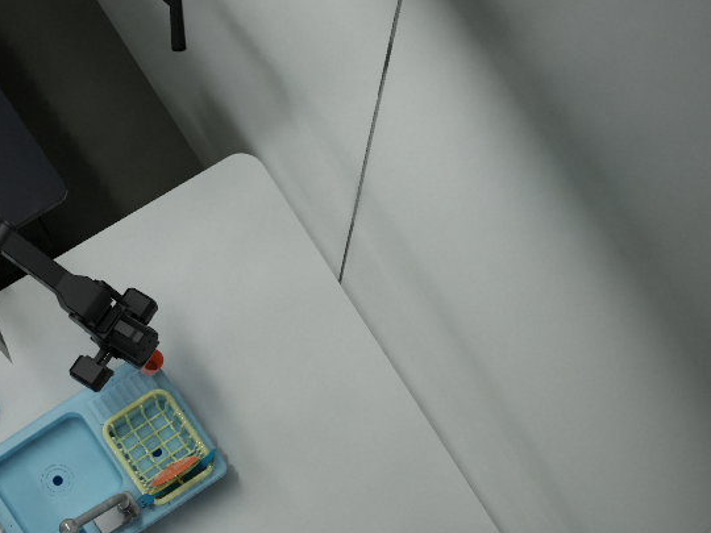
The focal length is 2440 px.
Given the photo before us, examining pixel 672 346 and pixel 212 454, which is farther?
pixel 212 454

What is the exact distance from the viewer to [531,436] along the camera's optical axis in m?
3.785

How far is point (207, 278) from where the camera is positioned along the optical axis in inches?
177.84

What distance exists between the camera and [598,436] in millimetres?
3402

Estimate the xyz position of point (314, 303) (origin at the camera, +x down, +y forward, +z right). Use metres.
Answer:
(0.068, 4.519, -0.077)

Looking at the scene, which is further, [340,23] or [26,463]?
[26,463]

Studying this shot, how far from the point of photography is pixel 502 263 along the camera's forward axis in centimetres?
336.4

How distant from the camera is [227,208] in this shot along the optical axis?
4553mm

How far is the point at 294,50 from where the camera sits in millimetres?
3819

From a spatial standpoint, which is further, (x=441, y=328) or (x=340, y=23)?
(x=441, y=328)

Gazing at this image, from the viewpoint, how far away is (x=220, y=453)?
4.438m

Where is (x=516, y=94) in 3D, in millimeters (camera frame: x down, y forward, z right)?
(-203, 2866, 189)

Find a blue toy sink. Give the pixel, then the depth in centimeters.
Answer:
(42,450), 437.6 centimeters

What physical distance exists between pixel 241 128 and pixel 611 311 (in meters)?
1.706

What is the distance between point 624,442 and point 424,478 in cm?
119.4

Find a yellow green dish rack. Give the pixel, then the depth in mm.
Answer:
(204, 471), 4320 mm

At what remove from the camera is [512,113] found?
2.924 m

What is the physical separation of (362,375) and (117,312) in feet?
2.079

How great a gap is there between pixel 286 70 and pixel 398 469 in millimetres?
873
